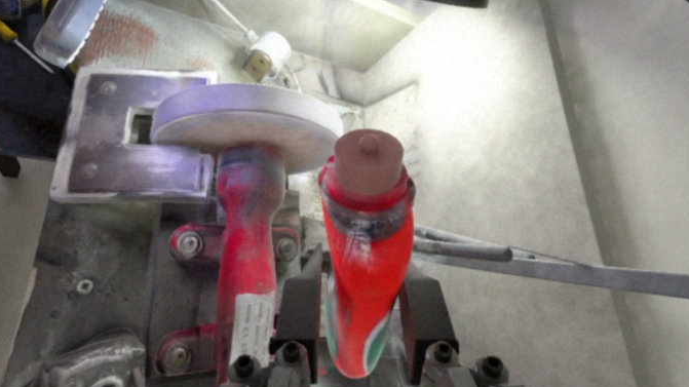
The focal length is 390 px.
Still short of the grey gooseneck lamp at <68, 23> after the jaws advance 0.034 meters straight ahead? yes
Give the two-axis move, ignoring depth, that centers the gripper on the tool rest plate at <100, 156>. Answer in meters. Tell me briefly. Slide 0.173 meters left and 0.000 meters up.
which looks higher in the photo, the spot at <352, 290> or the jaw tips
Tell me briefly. The jaw tips are higher in the photo.
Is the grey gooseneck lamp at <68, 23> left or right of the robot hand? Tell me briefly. Left for the grey gooseneck lamp at <68, 23>.
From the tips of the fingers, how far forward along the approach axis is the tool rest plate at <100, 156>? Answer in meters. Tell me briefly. 0.100 meters forward.
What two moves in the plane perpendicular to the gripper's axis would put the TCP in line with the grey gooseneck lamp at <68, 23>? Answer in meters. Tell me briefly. Shift 0.141 meters left and 0.092 meters up.
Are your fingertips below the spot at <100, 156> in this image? Yes.
